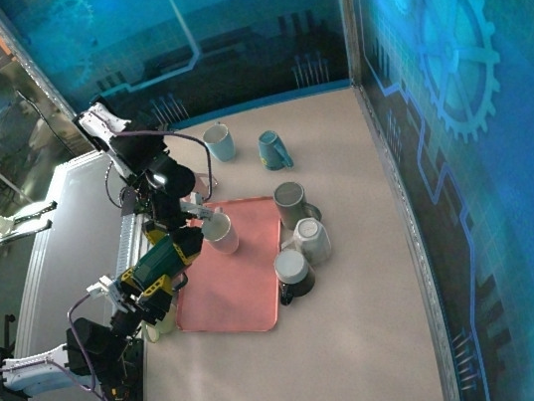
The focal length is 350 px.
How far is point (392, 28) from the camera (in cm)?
63.3
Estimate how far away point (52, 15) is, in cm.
77.8
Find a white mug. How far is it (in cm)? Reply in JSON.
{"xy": [319, 245], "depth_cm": 78.9}
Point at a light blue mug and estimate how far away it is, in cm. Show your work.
Position in the image: (220, 133)
Edges: (210, 127), (231, 159)
Apparent span = sqrt((231 - 210)^2 + (159 - 127)^2) = 38 px
Real span: about 12.0 cm
Distance = focal length * real span / apparent span = 350 * 12.0 / 38 = 110.5 cm
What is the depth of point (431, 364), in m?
0.686
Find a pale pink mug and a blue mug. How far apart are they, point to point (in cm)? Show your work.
Pale pink mug: at (221, 229), depth: about 92.6 cm
Blue mug: at (269, 156), depth: about 97.2 cm
Offset in the image plane: about 24.5 cm
Depth offset = 97.2 - 92.6 = 4.6 cm
Straight-line distance = sqrt(offset in the image plane^2 + depth offset^2) = sqrt(24.5^2 + 4.6^2) = 24.9 cm
